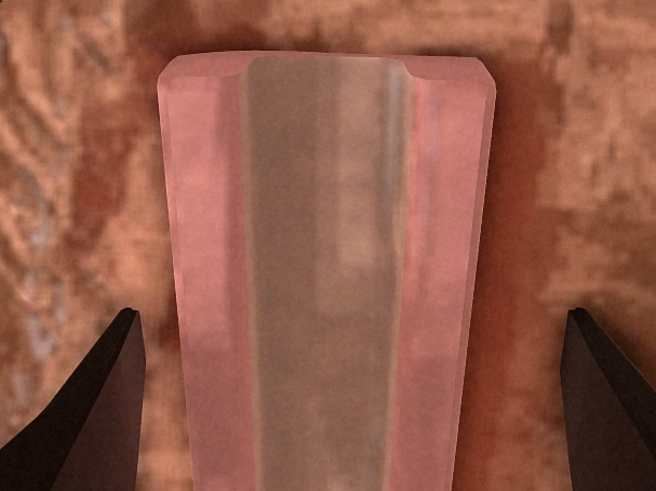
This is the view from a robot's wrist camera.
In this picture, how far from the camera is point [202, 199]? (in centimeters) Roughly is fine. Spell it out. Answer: Eleven centimetres
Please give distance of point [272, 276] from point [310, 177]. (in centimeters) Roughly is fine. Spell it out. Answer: Two centimetres
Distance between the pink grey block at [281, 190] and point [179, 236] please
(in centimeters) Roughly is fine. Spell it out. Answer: Two centimetres
